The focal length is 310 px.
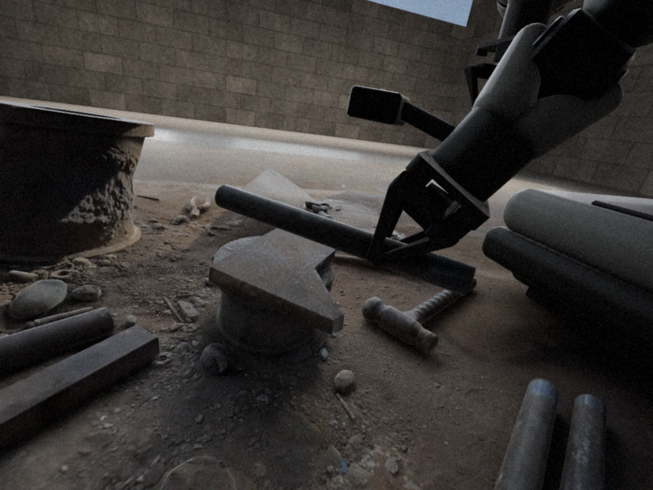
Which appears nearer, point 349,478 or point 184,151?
point 349,478

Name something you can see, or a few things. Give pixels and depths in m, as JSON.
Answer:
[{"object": "dark round rod", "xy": [23, 346], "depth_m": 0.312}, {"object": "anvil plate", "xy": [276, 265], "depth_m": 0.366}, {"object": "grey pipe", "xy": [518, 470], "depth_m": 0.254}, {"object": "dark metal pipe", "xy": [275, 211], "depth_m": 0.319}, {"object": "steel bar", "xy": [23, 412], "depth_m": 0.251}, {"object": "grey hammer", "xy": [380, 312], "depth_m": 0.458}]

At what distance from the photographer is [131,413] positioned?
0.953ft

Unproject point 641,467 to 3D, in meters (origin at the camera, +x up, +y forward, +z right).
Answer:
(-0.226, 0.310, 0.320)

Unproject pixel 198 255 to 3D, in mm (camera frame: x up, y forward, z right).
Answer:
(-21, 603, -253)

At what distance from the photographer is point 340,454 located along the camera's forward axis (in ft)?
0.932

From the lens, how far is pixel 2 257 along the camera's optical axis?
46.0 cm

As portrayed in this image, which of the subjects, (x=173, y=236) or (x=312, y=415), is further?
(x=173, y=236)

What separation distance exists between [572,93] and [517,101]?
3.9 centimetres

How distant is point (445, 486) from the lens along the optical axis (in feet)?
0.878

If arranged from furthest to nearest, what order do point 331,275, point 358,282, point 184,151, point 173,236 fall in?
point 184,151 → point 173,236 → point 358,282 → point 331,275

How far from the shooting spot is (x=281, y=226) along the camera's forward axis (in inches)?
12.62

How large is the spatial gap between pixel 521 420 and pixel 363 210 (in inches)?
30.84

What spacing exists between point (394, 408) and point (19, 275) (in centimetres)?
53.1

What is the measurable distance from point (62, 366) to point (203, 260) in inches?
11.98

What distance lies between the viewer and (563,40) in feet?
0.646

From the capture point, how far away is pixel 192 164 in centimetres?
146.2

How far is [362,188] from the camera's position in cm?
148.6
